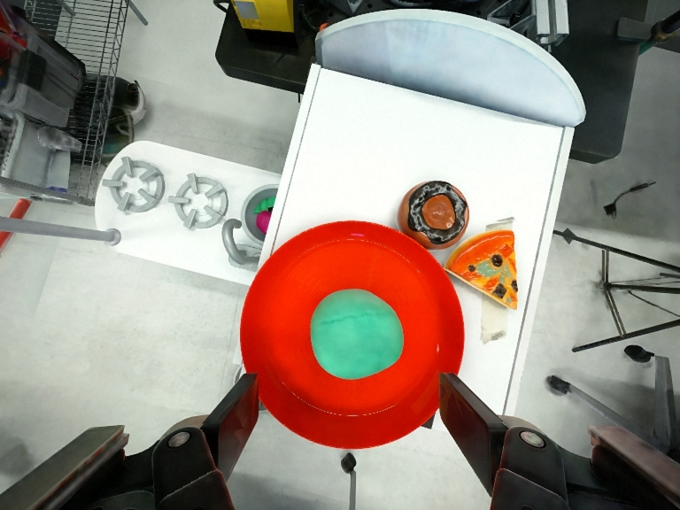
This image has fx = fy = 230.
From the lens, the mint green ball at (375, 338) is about 140 millimeters away.
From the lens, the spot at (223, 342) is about 1010 millimeters away.
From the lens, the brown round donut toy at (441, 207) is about 190 millimeters away.
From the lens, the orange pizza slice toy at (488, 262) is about 193 millimeters away.
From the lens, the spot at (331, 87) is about 215 millimeters away.
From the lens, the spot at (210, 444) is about 70 millimeters away.
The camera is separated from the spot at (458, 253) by 195 millimeters.
